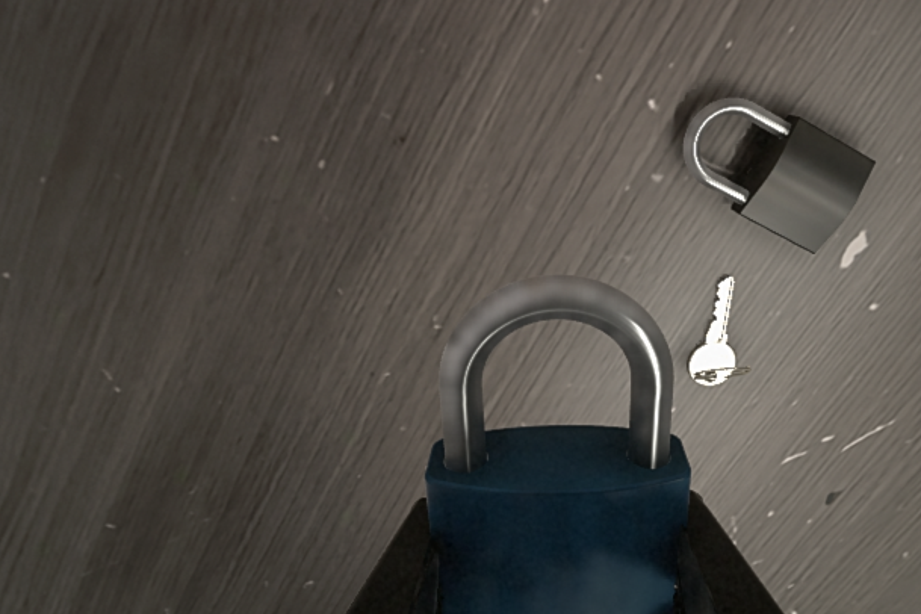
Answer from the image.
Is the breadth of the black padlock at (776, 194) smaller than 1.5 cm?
no
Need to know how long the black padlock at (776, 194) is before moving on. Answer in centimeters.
about 5.3 cm
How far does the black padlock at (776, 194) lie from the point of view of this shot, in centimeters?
about 16.8 cm
